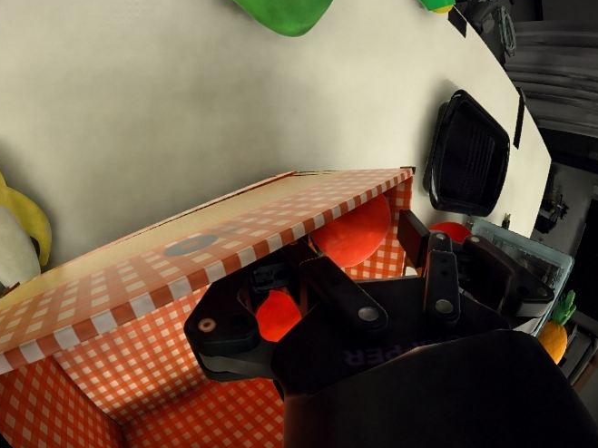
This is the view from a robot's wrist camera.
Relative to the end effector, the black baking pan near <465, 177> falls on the right.
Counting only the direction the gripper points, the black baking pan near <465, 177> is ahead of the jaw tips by 0.192 m.
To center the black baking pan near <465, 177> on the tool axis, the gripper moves 0.218 m right and 0.023 m down.
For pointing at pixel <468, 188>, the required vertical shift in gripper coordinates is down.
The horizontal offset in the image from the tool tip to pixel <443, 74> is 0.144 m right.
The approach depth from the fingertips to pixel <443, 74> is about 0.161 m.
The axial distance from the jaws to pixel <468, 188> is 0.198 m.
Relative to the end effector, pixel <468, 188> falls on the right.
